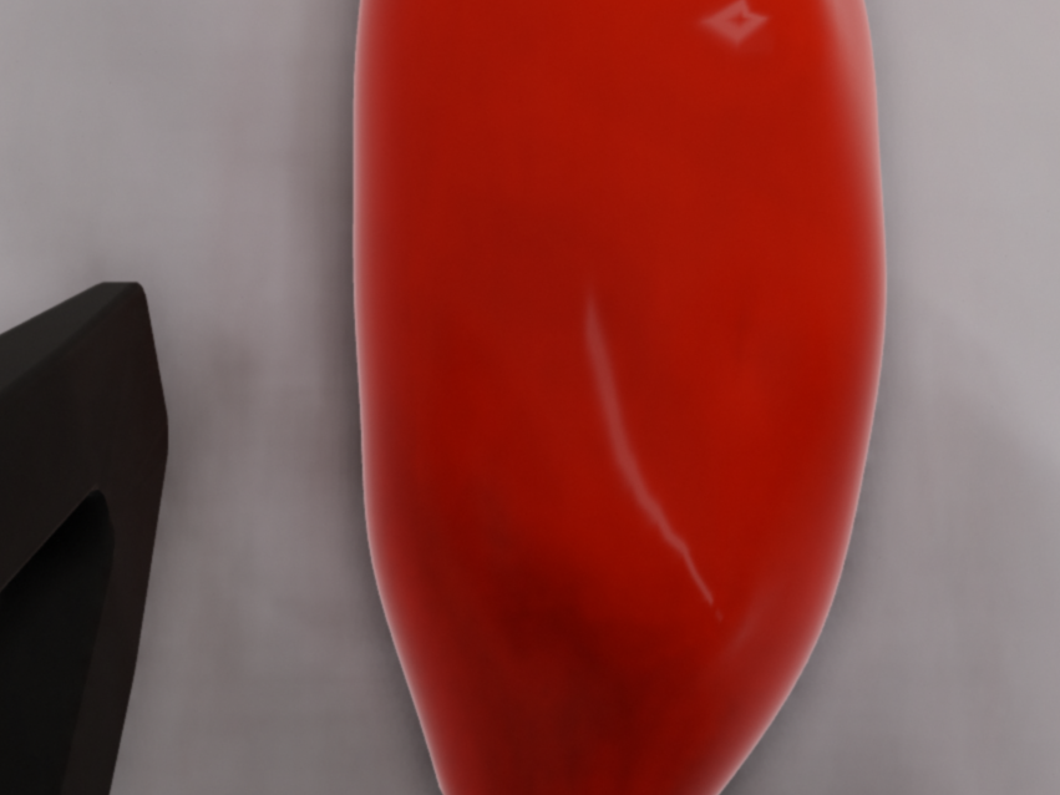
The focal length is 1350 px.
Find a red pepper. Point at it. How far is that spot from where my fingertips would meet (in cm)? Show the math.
Where the fingertips would meet: at (652, 348), depth ≈ 9.3 cm
Red pepper: at (527, 171), depth ≈ 9.7 cm
Forward = object depth - fingertip depth = 9.7 - 9.3 = 0.4 cm
Right of the fingertips ≈ -0.9 cm
Down from the fingertips ≈ -1.2 cm
Total distance = √(forward² + right² + down²) = √(0.4² + (-0.9)² + (-1.2)²) = 1.6 cm
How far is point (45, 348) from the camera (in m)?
0.07
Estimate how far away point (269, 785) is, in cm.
13.0
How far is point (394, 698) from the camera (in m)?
0.13
